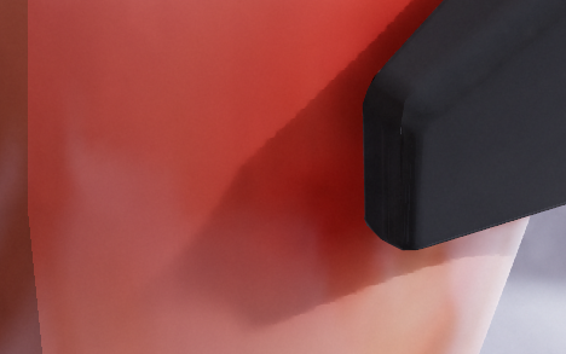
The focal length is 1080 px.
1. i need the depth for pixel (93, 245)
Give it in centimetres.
The camera is 7.0 centimetres from pixel (93, 245).
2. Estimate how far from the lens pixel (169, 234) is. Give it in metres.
It's about 0.069 metres away.
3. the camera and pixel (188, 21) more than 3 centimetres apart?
Yes.
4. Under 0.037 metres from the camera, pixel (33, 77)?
No.
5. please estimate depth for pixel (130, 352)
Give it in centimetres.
Around 7.8 centimetres.
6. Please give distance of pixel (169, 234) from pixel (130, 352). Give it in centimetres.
The distance is about 1.3 centimetres.
